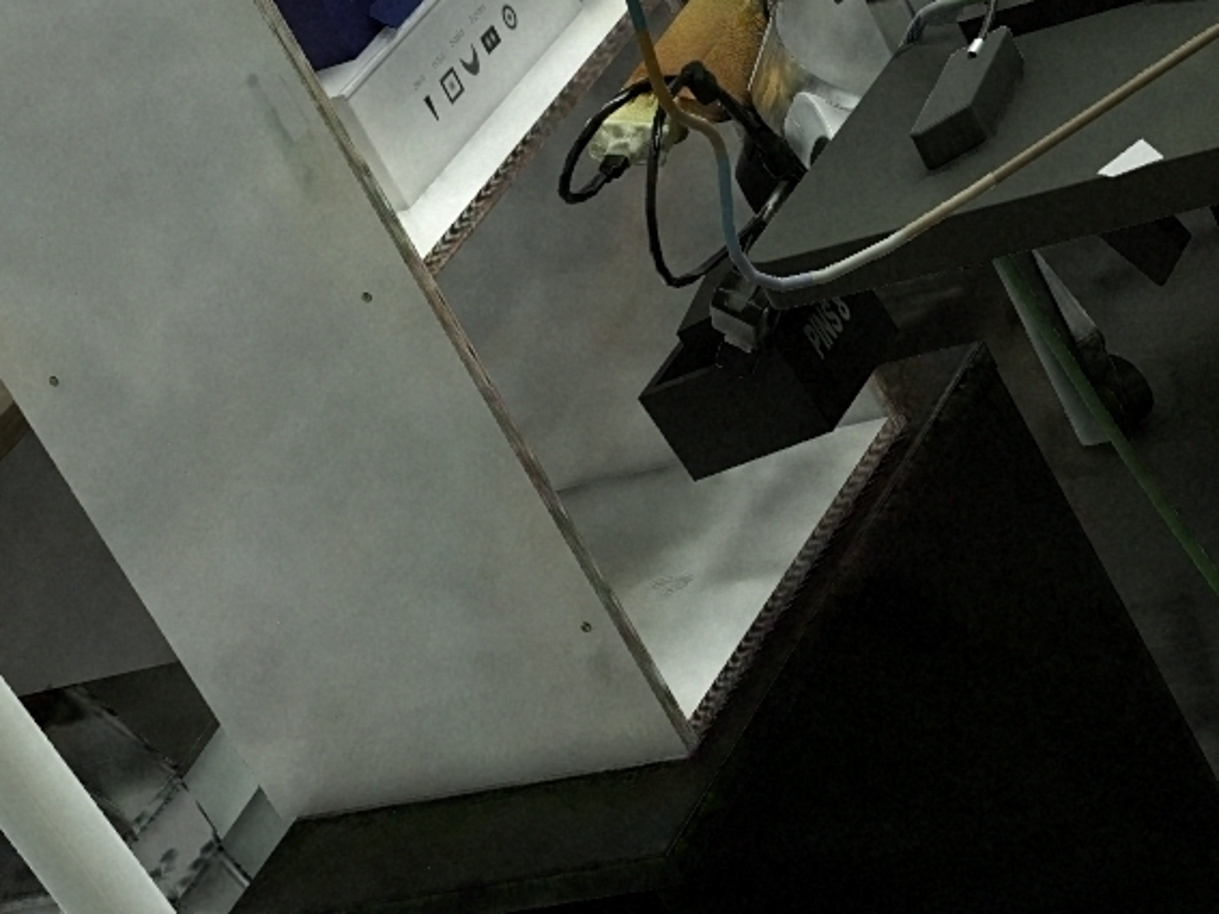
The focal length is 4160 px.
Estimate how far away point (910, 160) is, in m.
1.609
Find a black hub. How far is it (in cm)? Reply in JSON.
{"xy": [981, 97], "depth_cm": 158.8}
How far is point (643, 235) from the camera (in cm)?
239.8
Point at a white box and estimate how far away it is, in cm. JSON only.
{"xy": [416, 138], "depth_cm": 217.8}
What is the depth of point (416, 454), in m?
2.163
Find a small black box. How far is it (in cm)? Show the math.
Position in the image: (712, 426)
Edge pixels: (654, 423), (898, 334)
Size in pixels = sqrt((898 - 654)^2 + (423 - 334)^2) = 260 px
Actual size ≈ 14.3 cm
Distance from the camera = focal length * actual size / size in pixels = 4160 * 14.3 / 260 = 228.8 cm
